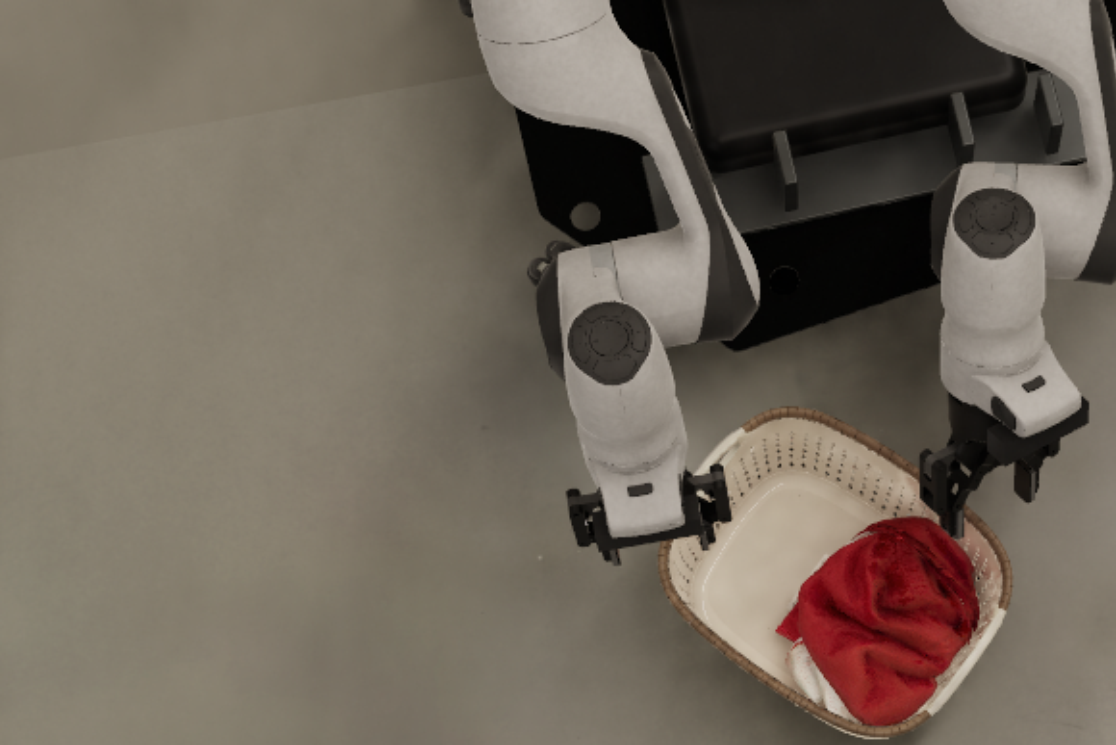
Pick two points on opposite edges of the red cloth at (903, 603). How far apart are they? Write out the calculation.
True size ≈ 17.8 cm
Endpoints: (827, 680), (960, 547)
Size in the image = √((960 − 827)² + (680 − 547)²) = 188 px
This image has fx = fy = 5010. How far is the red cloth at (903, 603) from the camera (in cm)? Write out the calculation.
Depth = focal length × true size / size in the image = 5010 × 17.8 / 188 = 474.4 cm
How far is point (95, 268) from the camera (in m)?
4.623
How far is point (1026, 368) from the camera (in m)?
4.237
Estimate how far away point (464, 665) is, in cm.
457.5
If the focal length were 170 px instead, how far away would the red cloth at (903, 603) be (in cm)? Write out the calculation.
Depth = focal length × true size / size in the image = 170 × 17.8 / 188 = 16.1 cm
